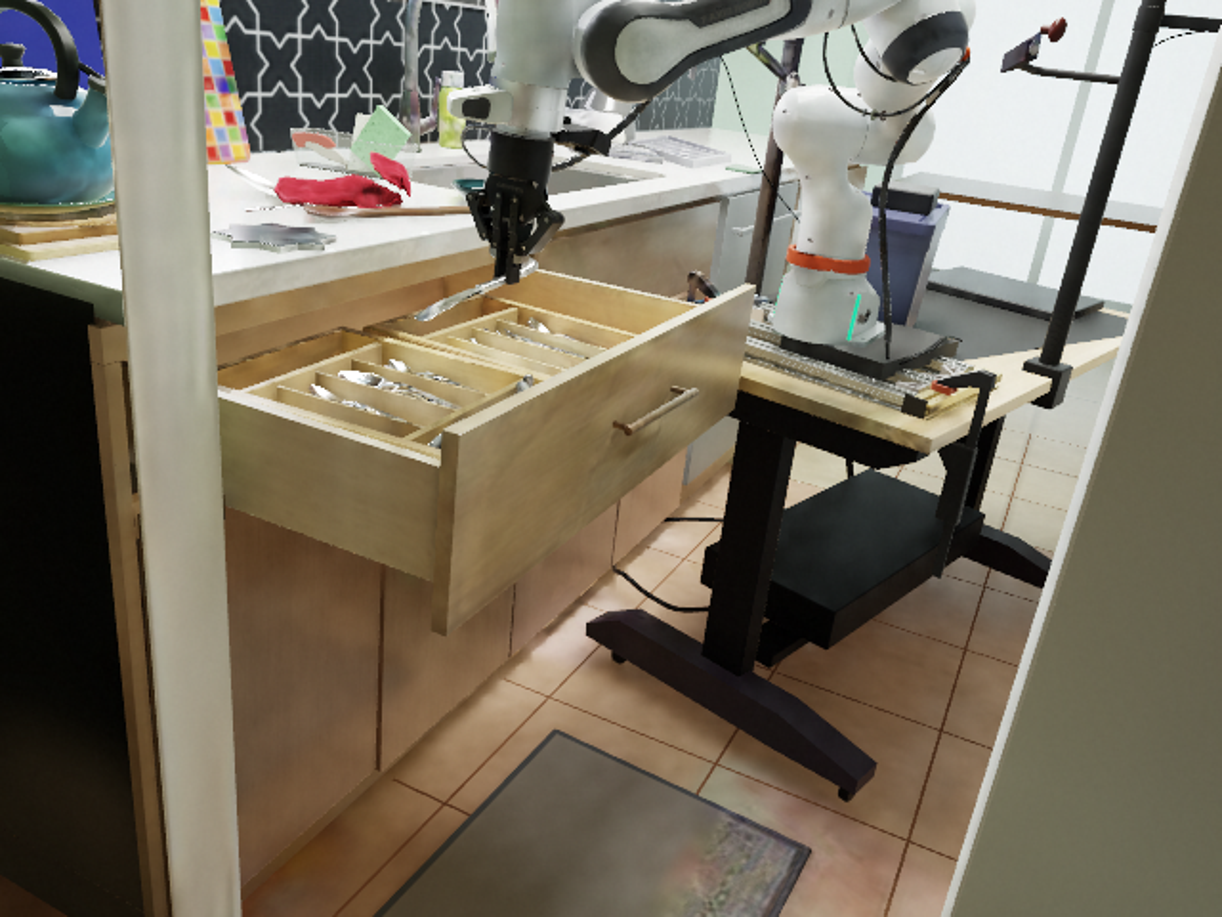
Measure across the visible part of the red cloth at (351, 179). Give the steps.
True size ≈ 19.4 cm
Opposite edges: (277, 179), (410, 179)
Size in pixels = 410 − 277 = 133 px
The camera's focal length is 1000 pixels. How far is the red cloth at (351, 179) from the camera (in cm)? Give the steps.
Depth = focal length × true size / size in pixels = 1000 × 19.4 / 133 = 145.9 cm
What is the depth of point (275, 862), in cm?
147.5
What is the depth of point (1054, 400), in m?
1.776
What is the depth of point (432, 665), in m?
1.699
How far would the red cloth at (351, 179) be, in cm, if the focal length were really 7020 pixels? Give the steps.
Depth = focal length × true size / size in pixels = 7020 × 19.4 / 133 = 1024.0 cm
